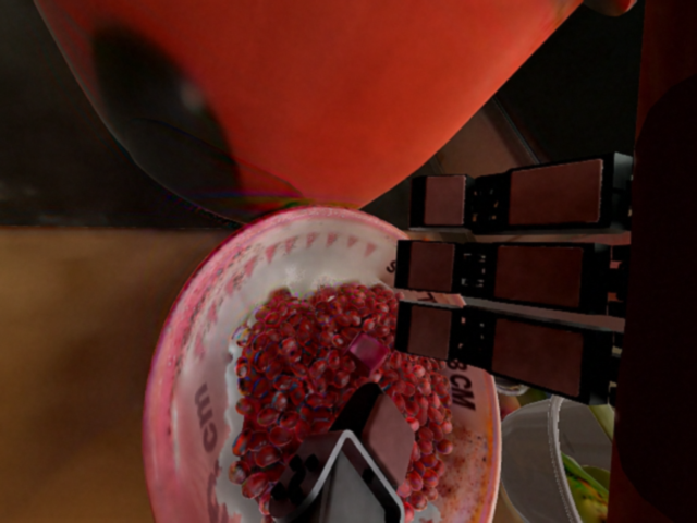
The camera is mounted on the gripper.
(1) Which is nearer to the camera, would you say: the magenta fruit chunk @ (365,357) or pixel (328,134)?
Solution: Pixel (328,134) is nearer the lens.
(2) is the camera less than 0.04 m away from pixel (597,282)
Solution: nope
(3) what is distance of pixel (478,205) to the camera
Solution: It's about 0.13 m away.
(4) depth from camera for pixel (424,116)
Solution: 0.12 m.
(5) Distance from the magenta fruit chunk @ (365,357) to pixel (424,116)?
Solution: Somewhere around 0.12 m.
